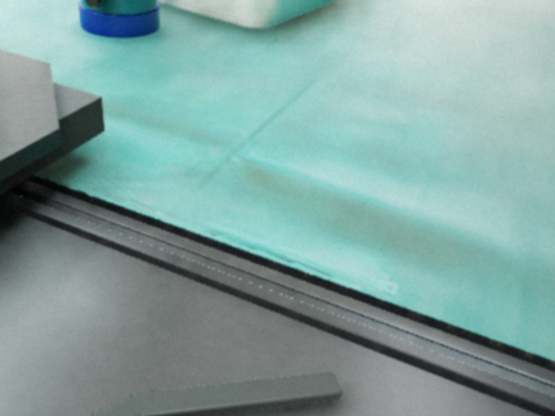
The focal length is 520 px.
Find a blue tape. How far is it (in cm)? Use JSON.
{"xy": [120, 27], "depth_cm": 46.2}
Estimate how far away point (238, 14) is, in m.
0.51
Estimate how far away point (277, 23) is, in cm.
52.9
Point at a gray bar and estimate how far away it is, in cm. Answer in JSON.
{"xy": [294, 393], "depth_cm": 18.0}
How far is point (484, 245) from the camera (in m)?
0.26
